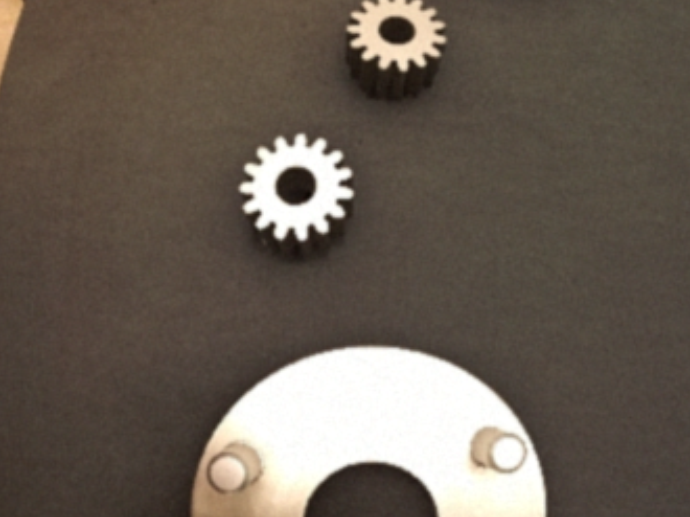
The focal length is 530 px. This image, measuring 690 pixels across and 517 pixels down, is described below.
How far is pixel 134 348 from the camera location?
0.669ft

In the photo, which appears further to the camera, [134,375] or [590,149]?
[590,149]

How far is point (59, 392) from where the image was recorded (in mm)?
199

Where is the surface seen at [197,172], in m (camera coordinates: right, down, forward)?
(-0.063, -0.037, 0.221)

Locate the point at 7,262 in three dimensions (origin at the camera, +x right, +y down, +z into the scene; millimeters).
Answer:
(-156, 2, 212)

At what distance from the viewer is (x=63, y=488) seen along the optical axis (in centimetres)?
19.0

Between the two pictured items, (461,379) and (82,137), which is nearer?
(461,379)

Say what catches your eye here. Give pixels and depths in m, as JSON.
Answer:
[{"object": "gear", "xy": [300, 220], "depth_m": 0.189}, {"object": "silver carrier plate", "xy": [289, 436], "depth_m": 0.189}]

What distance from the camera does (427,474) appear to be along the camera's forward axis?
18.6cm

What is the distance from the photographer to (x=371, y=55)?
20.5cm

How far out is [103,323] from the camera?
206 mm

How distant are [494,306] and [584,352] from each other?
0.044 metres

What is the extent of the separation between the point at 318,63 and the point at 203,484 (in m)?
0.186

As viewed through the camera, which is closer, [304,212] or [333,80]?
[304,212]

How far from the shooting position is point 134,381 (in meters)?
0.201

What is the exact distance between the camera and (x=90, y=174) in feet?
0.726

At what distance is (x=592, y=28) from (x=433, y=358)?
7.48 inches

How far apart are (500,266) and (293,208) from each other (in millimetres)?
87
